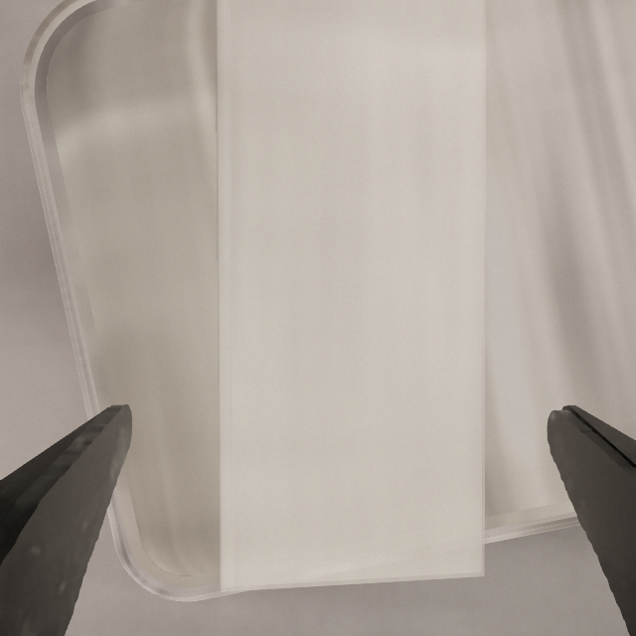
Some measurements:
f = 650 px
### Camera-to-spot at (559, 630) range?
The spot at (559, 630) lies at roughly 0.229 metres from the camera.

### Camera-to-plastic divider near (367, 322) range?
The plastic divider near (367, 322) lies at roughly 0.130 metres from the camera.

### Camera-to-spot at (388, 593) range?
The spot at (388, 593) lies at roughly 0.229 metres from the camera.

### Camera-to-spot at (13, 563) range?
The spot at (13, 563) lies at roughly 0.067 metres from the camera.

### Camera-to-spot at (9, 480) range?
The spot at (9, 480) lies at roughly 0.079 metres from the camera.

